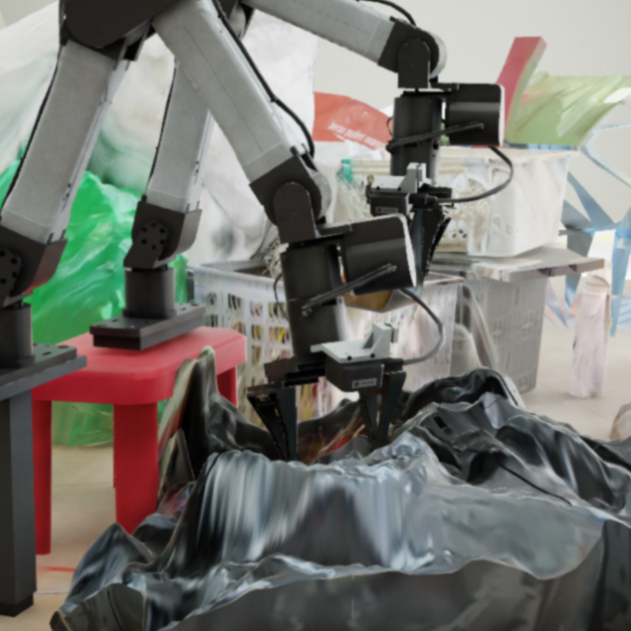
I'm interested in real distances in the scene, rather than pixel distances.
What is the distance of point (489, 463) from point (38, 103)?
3.938 ft

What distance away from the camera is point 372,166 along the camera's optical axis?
237.5 cm

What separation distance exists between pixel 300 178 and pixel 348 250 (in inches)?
3.25

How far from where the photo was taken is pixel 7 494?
1.420 m

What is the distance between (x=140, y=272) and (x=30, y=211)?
348 millimetres

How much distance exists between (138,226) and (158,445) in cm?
27.2

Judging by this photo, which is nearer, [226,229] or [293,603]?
[293,603]

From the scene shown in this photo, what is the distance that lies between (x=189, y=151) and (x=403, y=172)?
0.865 feet

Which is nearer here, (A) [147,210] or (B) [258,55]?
(A) [147,210]

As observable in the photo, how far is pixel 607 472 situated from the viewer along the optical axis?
124.4 cm

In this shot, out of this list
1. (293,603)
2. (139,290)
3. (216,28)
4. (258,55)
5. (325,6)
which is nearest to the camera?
(293,603)

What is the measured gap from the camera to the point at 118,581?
1.150 metres

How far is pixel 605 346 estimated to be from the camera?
2443 millimetres

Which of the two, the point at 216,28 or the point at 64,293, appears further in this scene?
the point at 64,293

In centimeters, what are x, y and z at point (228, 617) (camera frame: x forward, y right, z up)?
(105.4, -6.6, -22.8)

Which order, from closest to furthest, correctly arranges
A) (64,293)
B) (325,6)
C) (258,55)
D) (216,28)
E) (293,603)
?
(293,603) → (216,28) → (325,6) → (64,293) → (258,55)

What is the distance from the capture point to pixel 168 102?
1.686 m

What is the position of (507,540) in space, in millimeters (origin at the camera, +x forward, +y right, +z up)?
(1058, 145, -171)

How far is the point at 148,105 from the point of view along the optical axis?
2201 millimetres

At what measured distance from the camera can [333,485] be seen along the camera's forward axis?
111.6cm

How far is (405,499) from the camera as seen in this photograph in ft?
3.584

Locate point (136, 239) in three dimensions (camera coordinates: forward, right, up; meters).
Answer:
(1.683, -0.216, 0.092)

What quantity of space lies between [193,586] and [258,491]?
94 millimetres
